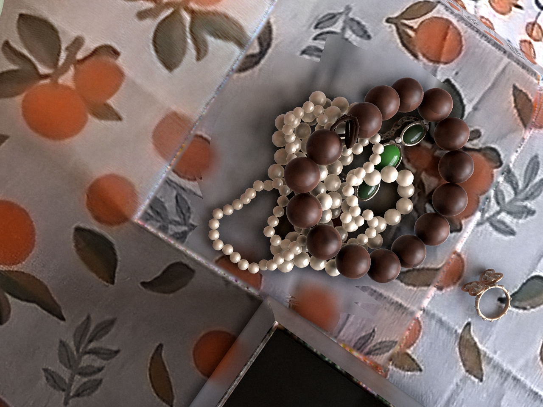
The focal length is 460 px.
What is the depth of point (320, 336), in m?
0.183
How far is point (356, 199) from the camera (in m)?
0.189
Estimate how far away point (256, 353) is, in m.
0.143
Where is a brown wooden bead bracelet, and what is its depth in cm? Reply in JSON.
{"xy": [374, 112], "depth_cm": 17.9}
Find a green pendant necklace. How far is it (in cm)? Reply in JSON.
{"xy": [414, 129], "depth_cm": 20.2}
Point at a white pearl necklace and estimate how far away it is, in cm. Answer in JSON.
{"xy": [236, 204], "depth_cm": 19.9}
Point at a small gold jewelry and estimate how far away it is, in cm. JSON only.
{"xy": [493, 277], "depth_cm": 19.9}
